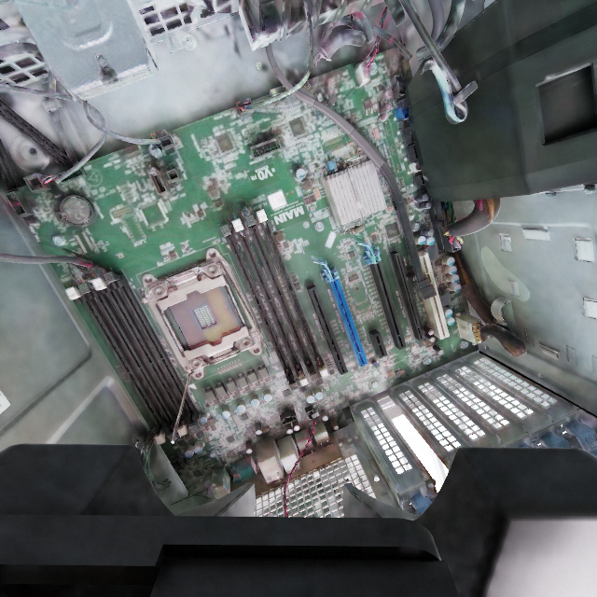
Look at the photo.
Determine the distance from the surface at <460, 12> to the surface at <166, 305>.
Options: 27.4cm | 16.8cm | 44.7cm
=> 27.4cm
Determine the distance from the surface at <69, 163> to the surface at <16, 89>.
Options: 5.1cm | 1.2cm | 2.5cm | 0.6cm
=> 5.1cm
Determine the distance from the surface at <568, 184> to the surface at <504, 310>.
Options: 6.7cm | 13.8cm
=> 13.8cm
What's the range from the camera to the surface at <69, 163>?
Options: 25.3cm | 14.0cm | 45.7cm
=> 25.3cm
